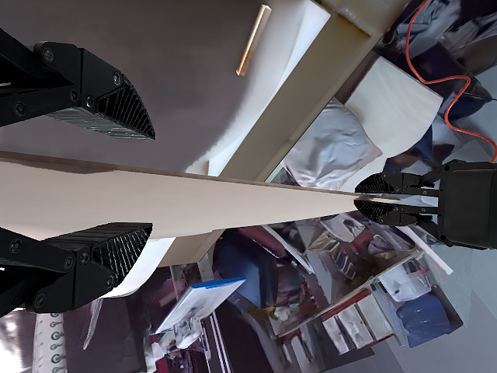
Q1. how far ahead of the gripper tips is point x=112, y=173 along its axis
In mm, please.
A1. 7 mm

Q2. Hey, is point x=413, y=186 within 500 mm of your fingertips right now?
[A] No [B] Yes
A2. B

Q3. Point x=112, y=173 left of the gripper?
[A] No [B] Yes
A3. B

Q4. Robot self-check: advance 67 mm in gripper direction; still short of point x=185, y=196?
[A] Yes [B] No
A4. A

